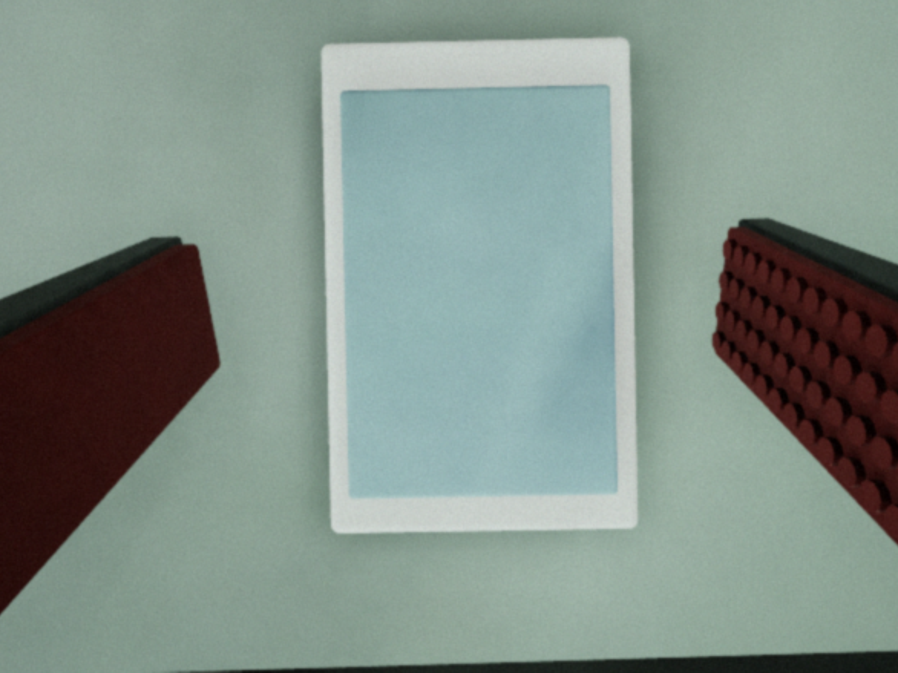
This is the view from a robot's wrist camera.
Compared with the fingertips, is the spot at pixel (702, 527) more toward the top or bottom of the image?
bottom
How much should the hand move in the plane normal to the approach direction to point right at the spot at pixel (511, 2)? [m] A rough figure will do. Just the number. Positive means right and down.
[0.01, -0.05]
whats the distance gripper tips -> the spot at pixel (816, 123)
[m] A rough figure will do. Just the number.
0.11
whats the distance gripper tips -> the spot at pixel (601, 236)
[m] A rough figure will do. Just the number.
0.03
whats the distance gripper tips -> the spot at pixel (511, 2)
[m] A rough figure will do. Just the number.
0.08
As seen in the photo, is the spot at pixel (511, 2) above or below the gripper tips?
above
